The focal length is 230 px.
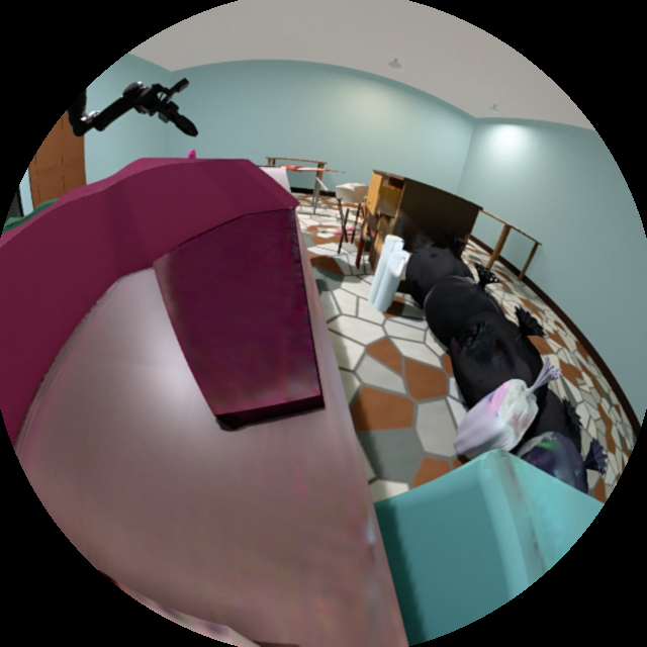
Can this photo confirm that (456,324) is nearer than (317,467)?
No

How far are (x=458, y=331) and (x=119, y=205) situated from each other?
46.54 inches

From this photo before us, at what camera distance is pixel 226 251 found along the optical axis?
0.117m

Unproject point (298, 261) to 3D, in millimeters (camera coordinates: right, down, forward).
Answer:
(-13, -33, 118)

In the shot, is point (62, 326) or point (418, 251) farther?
point (418, 251)

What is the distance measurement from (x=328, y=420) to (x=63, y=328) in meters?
0.116

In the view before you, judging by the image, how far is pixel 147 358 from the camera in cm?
6.0

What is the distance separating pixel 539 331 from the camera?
2.163 ft

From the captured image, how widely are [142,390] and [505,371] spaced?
0.941 meters

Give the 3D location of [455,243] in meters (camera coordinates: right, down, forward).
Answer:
(0.777, -0.474, 1.148)

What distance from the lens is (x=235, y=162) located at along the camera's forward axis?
0.203 metres

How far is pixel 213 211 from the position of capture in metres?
0.155

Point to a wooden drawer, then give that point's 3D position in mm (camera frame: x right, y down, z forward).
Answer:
[386,194], at (370, -755, 1171)

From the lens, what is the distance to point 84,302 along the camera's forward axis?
0.067m

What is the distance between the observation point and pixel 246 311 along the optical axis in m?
0.081

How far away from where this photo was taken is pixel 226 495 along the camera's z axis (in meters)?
0.038

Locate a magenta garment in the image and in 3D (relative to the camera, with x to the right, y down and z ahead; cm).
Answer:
(97, 222), at (-14.4, -6.4, 8.6)

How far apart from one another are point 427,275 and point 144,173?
1.335 m

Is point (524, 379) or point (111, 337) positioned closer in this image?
point (111, 337)
